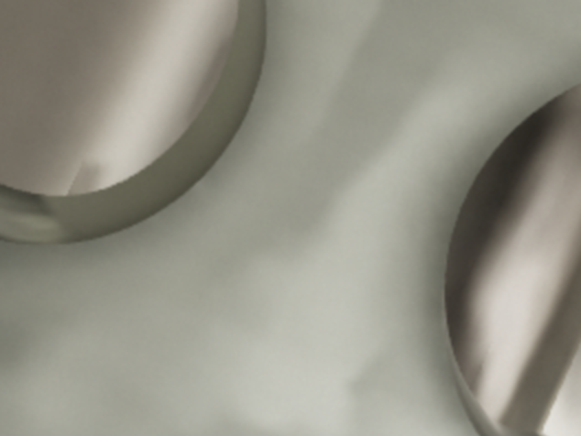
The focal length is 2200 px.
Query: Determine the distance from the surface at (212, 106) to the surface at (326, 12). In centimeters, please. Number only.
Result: 2.1
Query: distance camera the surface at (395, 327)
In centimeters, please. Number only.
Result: 24.2
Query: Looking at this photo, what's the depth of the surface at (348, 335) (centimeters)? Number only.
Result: 24.3
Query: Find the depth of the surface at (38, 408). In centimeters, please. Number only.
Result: 24.6
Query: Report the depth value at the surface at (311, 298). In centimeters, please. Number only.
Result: 24.4
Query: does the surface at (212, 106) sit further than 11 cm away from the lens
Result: yes
